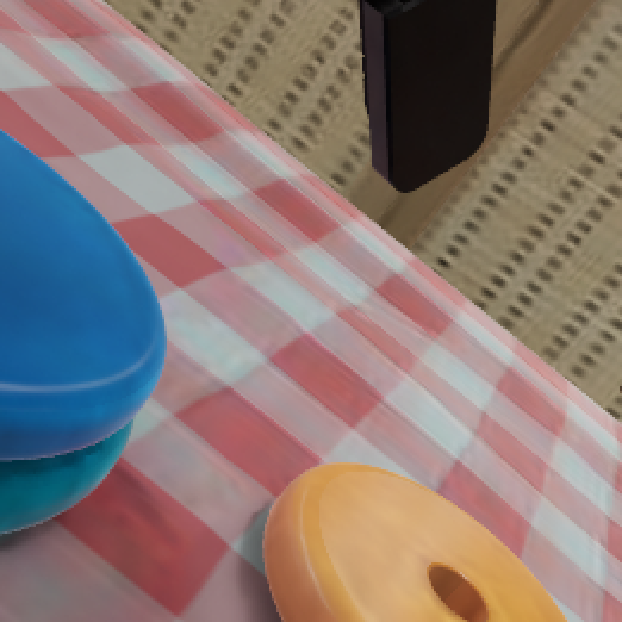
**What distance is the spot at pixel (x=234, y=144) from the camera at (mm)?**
445

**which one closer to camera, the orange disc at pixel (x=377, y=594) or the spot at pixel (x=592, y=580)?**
orange disc at pixel (x=377, y=594)

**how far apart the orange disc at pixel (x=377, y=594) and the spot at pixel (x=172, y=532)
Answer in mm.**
42

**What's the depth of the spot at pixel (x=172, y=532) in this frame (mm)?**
202

